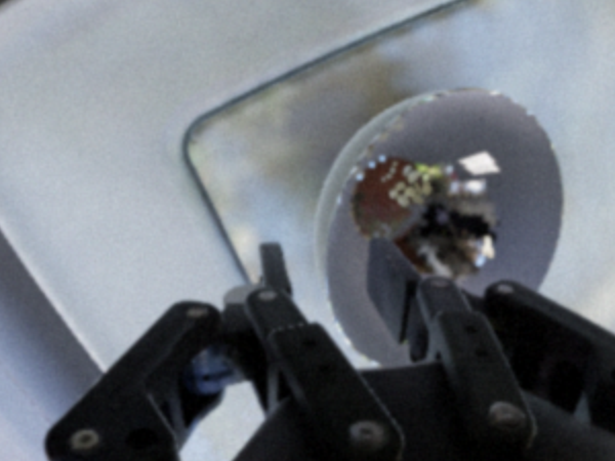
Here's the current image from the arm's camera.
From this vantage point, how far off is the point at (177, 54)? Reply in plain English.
I'd estimate 18.8 centimeters.

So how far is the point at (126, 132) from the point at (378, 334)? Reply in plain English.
14.2 centimeters

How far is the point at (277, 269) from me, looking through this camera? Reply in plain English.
Its depth is about 14.5 centimeters.

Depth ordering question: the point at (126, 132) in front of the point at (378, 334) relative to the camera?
yes

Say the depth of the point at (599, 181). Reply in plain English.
The depth is 30.4 centimeters.

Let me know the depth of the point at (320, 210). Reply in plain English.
18.2 centimeters or so.

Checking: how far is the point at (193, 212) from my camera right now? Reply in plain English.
Depth: 21.4 centimeters.

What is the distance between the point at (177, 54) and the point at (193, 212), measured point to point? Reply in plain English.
7.0 centimeters

